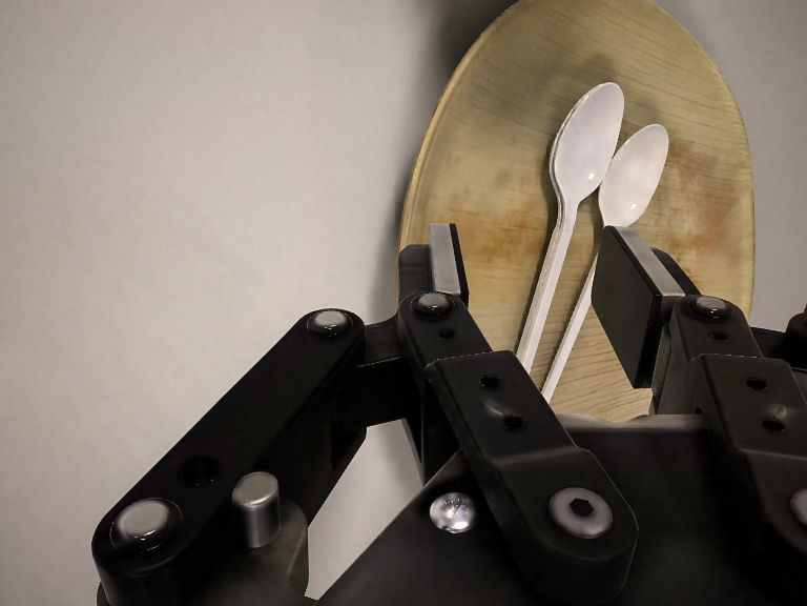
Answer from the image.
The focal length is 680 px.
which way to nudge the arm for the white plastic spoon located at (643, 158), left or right It's right for the white plastic spoon located at (643, 158).
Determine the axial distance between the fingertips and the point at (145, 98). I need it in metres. 0.058 metres forward.
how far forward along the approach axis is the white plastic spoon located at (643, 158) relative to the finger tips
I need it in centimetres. Close to 17.8 centimetres.
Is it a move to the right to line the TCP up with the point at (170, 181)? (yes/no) no
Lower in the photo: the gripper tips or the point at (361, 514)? In the photo, the point at (361, 514) appears lower than the gripper tips.
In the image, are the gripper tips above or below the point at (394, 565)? The gripper tips appear above the point at (394, 565) in the image.
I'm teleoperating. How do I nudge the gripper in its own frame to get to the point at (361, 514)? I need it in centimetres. The fingertips will meet the point at (361, 514) after a gripper-frame move of 4.5 centimetres to the left, 13.6 centimetres down and 4.5 centimetres forward.
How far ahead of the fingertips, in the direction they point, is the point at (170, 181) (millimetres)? About 52 millimetres.
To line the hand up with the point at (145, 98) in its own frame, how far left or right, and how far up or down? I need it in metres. Aligning the claw with the point at (145, 98) in the gripper's own frame takes 0.106 metres to the left and 0.026 metres up.
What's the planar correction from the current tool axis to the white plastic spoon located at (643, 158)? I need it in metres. The sideways and vertical offset from the gripper's axis to the white plastic spoon located at (643, 158) is 0.093 metres to the right and 0.032 metres down.
